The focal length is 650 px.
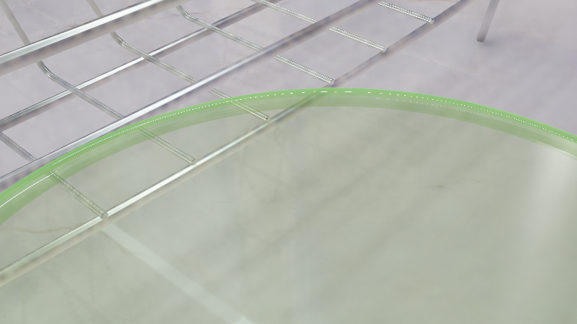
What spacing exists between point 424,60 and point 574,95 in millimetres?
63

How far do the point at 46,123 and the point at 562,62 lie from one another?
0.22 metres

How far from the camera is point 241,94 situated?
10.68 inches

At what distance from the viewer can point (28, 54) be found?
0.404 feet

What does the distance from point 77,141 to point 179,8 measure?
125 mm

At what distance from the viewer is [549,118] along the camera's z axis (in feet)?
0.80

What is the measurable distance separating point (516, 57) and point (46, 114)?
20.0 centimetres

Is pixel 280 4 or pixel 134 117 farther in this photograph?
pixel 280 4

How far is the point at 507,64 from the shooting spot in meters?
0.28

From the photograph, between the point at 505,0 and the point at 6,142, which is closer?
the point at 6,142

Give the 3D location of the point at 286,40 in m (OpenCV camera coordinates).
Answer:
(-0.001, -0.034, 0.183)

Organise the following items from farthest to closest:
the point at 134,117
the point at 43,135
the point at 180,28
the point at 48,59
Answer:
the point at 180,28 → the point at 48,59 → the point at 43,135 → the point at 134,117

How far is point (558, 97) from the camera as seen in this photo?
255 millimetres

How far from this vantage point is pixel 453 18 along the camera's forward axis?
1.046 feet

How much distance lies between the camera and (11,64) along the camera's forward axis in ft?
0.40

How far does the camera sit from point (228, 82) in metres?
0.28

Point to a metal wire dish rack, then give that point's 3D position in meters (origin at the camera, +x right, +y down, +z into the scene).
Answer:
[111,23], at (-0.036, -0.028, 0.133)

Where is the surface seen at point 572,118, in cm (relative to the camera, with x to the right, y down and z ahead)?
(10.5, -1.6, 24.3)
